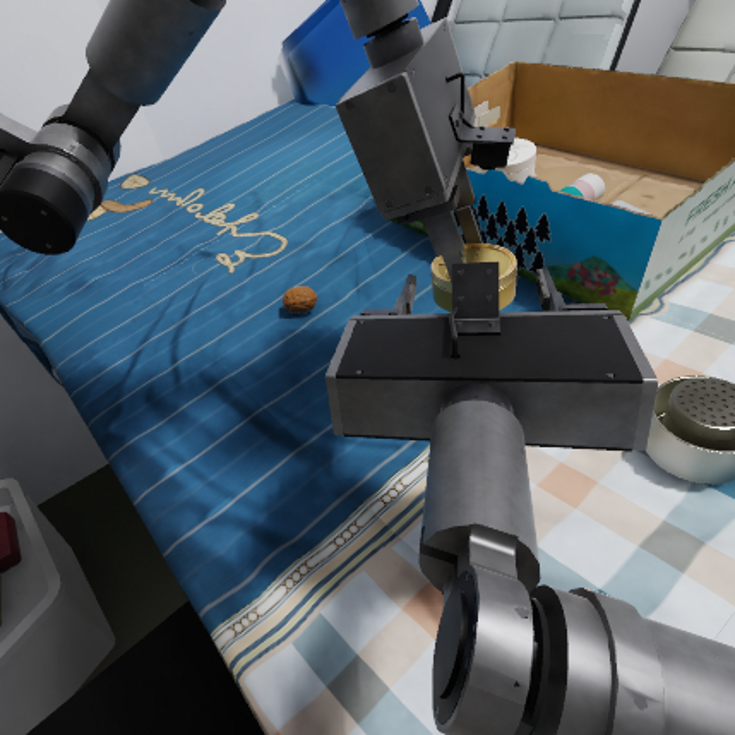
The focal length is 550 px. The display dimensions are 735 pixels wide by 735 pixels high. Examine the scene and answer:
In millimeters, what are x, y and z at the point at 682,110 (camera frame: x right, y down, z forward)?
(345, -295, 675)

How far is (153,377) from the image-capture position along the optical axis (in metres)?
0.613

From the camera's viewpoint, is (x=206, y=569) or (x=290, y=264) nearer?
(x=206, y=569)

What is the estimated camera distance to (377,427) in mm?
320

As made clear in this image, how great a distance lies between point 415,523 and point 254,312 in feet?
1.120

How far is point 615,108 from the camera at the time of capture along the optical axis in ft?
2.377

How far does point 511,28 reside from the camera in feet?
3.967

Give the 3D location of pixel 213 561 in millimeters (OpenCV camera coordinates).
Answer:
(-136, 163, 452)

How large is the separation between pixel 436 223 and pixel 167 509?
1.136 feet

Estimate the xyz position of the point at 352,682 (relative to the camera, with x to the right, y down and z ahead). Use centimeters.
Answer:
(-1.7, 21.4, 38.4)

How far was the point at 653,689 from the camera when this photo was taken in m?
0.166

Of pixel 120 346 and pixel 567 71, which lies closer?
pixel 120 346

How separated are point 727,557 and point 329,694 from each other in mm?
285

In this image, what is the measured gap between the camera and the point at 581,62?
111.0 cm

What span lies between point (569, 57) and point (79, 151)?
3.470 ft

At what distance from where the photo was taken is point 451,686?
0.175m

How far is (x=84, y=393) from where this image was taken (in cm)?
61.1

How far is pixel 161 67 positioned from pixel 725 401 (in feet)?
1.522

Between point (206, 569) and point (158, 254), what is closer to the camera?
point (206, 569)

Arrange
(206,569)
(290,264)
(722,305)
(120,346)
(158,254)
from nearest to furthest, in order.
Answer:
(206,569) < (722,305) < (120,346) < (290,264) < (158,254)

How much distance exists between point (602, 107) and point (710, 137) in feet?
0.420

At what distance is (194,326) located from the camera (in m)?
0.668

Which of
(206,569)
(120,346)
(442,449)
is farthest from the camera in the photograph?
(120,346)
